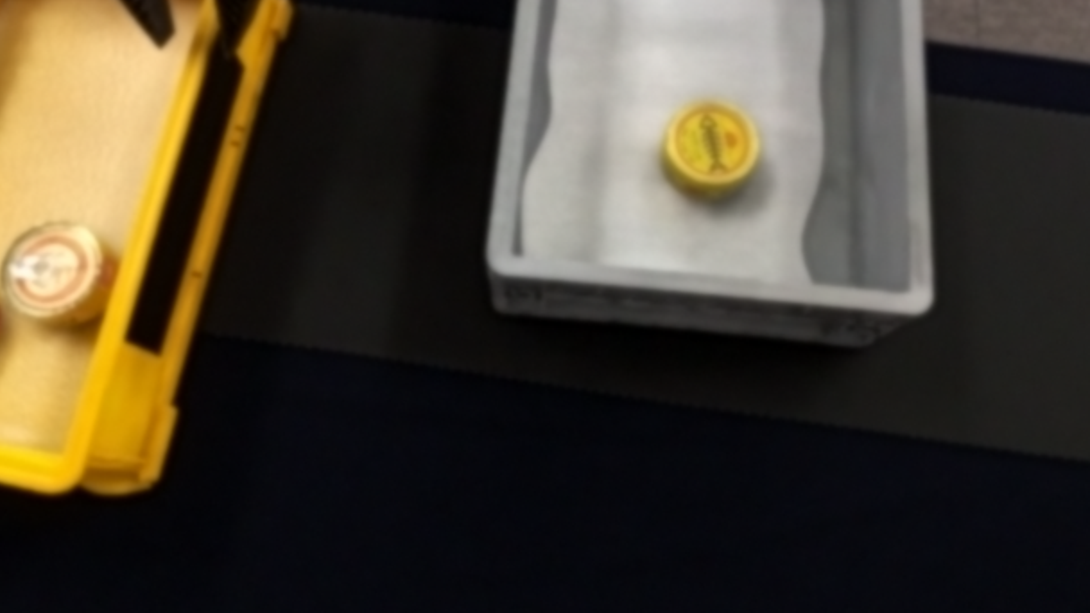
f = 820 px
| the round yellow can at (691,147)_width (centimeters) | 7.2 |
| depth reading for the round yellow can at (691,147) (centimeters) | 64.4 |
